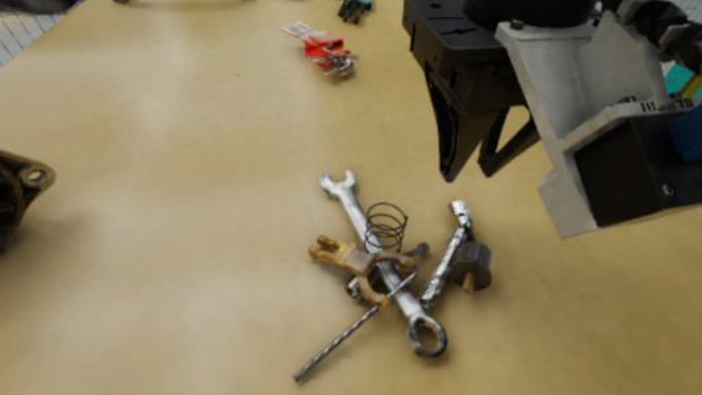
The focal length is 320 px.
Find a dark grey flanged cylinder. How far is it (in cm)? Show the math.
Position in the image: (475, 279)
Edges: (470, 240), (470, 293)
Span in the image = 293 - 240 = 53 px
Physical span ~ 3.7 cm
Depth = focal length * physical span / span in the image = 320 * 3.7 / 53 = 22.3 cm
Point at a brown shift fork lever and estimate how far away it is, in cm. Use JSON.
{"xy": [362, 263], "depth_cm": 20.3}
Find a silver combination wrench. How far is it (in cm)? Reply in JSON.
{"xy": [417, 312], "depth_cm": 19.7}
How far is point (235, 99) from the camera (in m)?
0.356
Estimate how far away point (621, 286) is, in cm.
23.6
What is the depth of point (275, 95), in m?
0.368
